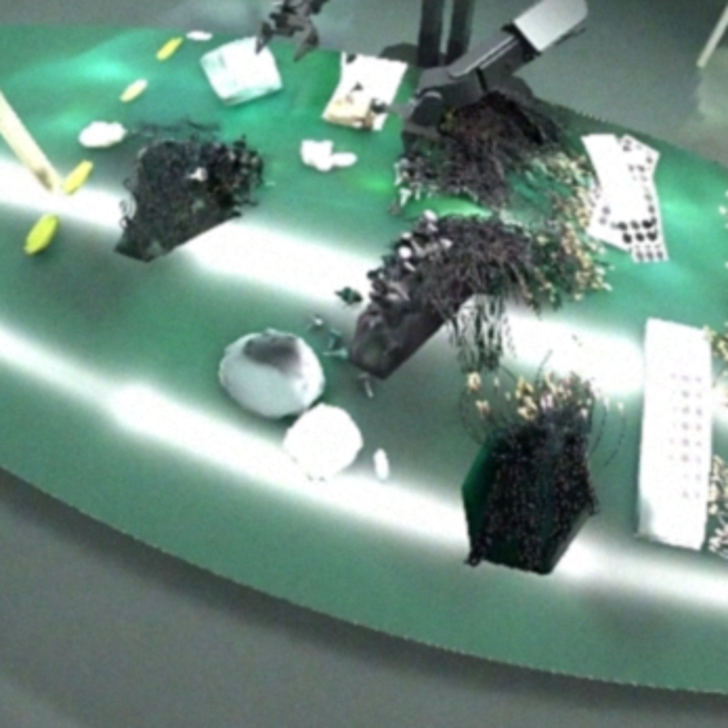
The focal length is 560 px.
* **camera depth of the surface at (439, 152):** 44.8 in
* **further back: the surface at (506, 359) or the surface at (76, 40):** the surface at (76, 40)
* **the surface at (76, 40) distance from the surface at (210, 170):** 32.6 in
